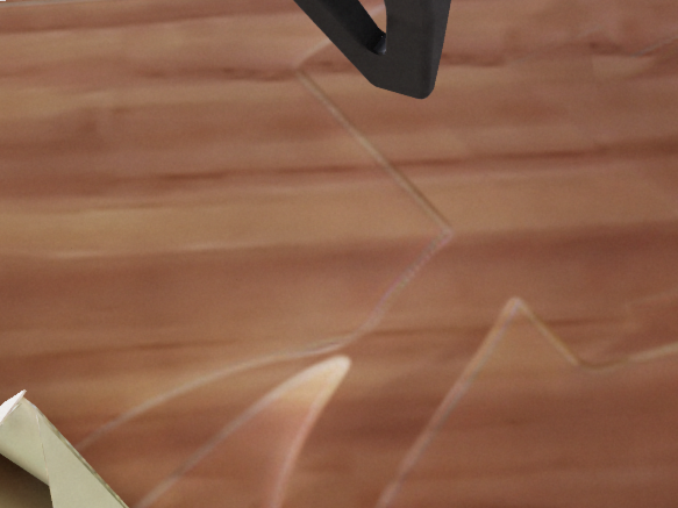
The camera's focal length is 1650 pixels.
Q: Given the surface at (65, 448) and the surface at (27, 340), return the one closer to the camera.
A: That's the surface at (65, 448).
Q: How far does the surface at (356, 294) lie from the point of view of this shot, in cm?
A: That's 46.1 cm.
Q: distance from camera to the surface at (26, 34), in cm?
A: It's 51.1 cm away.
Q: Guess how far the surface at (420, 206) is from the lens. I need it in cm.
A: I'd say 47.5 cm.
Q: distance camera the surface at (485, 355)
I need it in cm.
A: I'd say 45.1 cm.
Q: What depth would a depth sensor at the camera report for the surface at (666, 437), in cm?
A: That's 43.8 cm.
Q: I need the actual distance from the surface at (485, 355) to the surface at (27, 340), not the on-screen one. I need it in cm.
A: About 12.7 cm.
